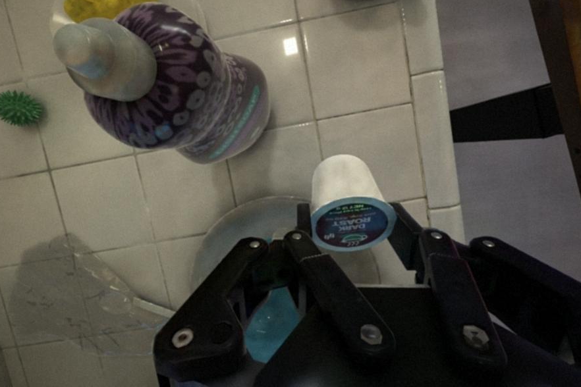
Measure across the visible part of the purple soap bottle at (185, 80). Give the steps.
Real size ≈ 5.7 cm
Opposite edges: (156, 149), (206, 32)
Size in pixels = sqrt((206 - 156)^2 + (149 - 32)^2) = 127 px
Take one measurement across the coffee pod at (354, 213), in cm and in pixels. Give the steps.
Real size ≈ 5.8 cm
Opposite edges: (354, 156), (354, 250)
Size in pixels = 250 - 156 = 94 px
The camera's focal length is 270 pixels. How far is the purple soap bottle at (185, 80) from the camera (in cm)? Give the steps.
Depth = focal length * real size / size in pixels = 270 * 5.7 / 127 = 12.1 cm
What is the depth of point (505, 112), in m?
0.637
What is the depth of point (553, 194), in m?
1.196
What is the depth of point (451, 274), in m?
0.088
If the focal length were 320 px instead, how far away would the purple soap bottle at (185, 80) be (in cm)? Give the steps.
Depth = focal length * real size / size in pixels = 320 * 5.7 / 127 = 14.4 cm
